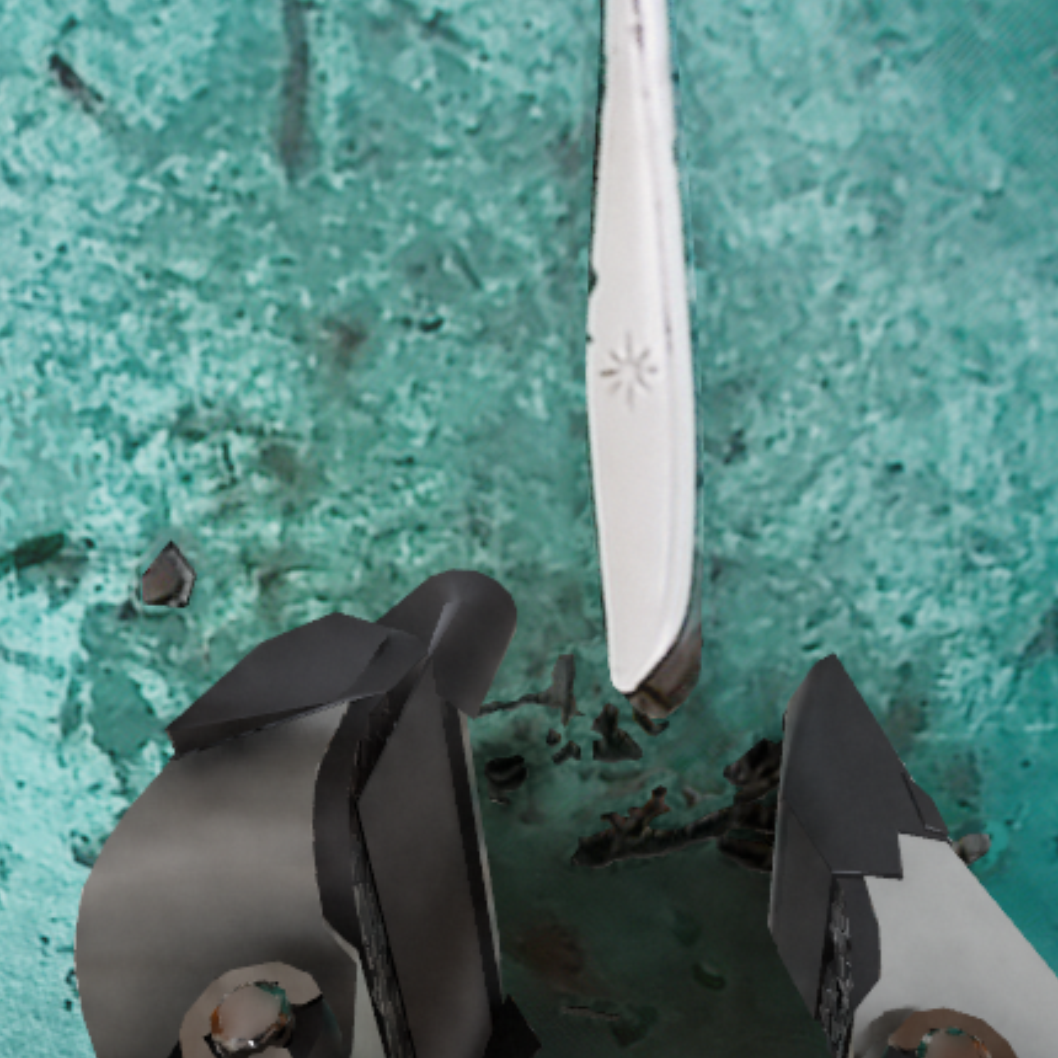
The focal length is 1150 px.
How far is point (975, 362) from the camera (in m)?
0.151
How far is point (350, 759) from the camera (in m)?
0.085
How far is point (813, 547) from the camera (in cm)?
16.0
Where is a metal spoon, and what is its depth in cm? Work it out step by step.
Position in the image: (636, 254)
Edge pixels: (588, 292), (696, 292)
Span in the image = 696 − 588 = 108 px
True span ≈ 1.4 cm
Depth = focal length × true span / span in the image = 1150 × 1.4 / 108 = 14.9 cm
